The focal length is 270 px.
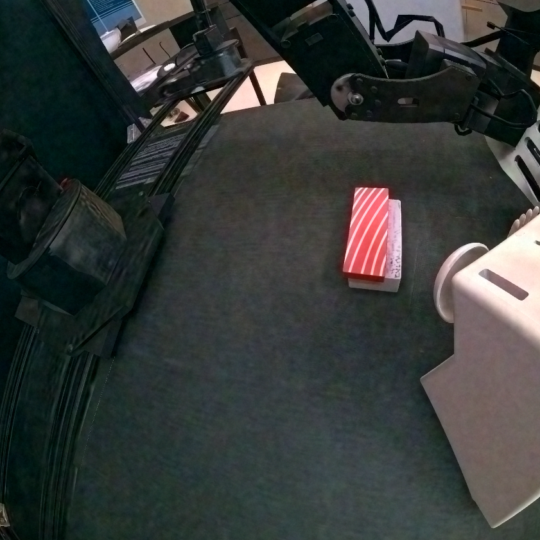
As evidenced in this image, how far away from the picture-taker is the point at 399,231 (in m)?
0.177

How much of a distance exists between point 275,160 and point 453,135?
0.703 feet

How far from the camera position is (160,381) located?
7.64 inches

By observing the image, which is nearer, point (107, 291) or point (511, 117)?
point (511, 117)

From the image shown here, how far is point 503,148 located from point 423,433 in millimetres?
194

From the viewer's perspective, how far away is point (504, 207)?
7.03 inches

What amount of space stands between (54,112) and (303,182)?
43.2cm

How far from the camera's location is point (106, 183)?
40.0 centimetres

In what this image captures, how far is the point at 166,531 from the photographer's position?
4.92 inches

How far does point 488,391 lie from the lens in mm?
65

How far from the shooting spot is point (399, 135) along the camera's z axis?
261 mm

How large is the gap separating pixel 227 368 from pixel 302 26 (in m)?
0.210

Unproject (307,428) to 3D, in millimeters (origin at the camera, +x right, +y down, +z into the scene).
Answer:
(24, 98, 148)

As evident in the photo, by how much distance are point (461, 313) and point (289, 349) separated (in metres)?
0.125

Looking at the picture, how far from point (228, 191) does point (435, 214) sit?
209 millimetres

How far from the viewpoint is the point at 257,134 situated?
0.337m

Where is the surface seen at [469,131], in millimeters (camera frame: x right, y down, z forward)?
(138, -97, 138)

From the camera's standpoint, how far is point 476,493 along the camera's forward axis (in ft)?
0.261

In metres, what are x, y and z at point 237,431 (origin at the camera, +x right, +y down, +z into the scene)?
(-0.021, 0.107, 0.158)

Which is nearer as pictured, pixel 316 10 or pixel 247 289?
pixel 316 10

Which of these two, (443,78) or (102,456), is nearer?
(443,78)

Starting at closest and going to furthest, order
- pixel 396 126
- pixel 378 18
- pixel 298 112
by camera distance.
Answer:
pixel 378 18 → pixel 396 126 → pixel 298 112

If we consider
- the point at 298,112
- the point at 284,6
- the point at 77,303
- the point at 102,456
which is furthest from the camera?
the point at 298,112
